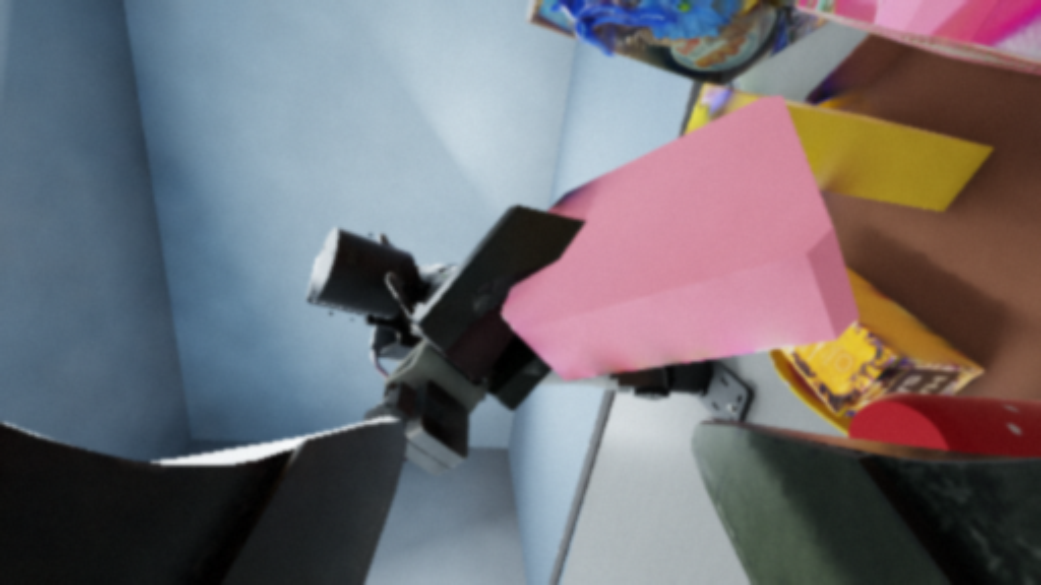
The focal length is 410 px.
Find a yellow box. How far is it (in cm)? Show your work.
Position in the image: (887, 163)
Endpoints: (874, 199), (890, 121)
Span in the image = √((890 − 874)² + (199 − 121)²) = 80 px
Actual span ≈ 5.4 cm
Distance from the camera = focal length × actual span / span in the image = 410 × 5.4 / 80 = 27.7 cm
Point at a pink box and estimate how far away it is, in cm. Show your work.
Position in the image: (684, 248)
Endpoints: (512, 328), (825, 208)
Span in the image = √((825 − 512)² + (328 − 208)²) = 335 px
Actual span ≈ 12.9 cm
Distance from the camera = focal length × actual span / span in the image = 410 × 12.9 / 335 = 15.8 cm
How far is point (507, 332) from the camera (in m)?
0.27
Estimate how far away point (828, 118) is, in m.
0.26
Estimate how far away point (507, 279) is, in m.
0.23
